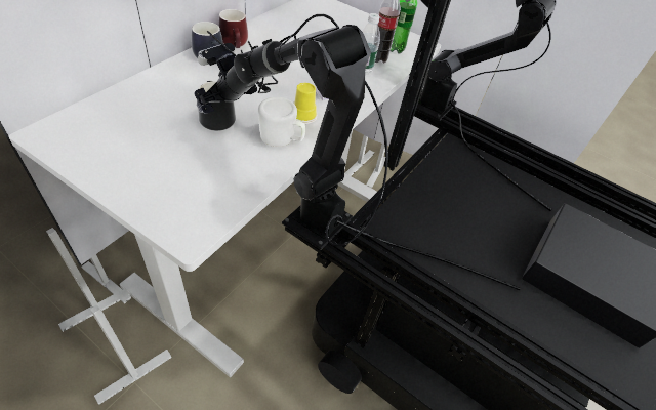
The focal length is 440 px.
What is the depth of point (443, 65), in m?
1.212
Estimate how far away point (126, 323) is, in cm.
151.7
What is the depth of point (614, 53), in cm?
133.8
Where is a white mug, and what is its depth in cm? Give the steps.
Pixel: (277, 132)
Edges: (281, 97), (281, 146)
Apparent size = 146 - 97 = 49 px
Real size: about 11.9 cm
Distance from the camera = focal length * real size / apparent size = 440 * 11.9 / 49 = 106.9 cm
